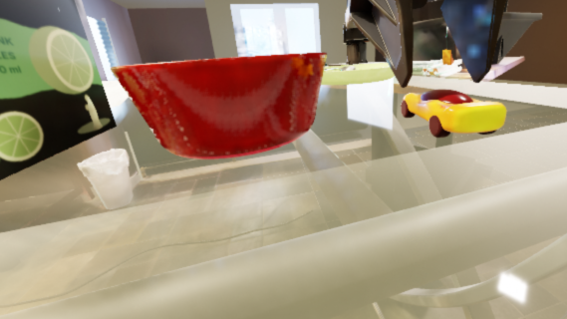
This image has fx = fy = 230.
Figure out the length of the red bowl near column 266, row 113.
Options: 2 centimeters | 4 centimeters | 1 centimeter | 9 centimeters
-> 9 centimeters
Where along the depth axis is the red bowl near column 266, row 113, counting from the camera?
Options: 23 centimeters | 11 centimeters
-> 11 centimeters
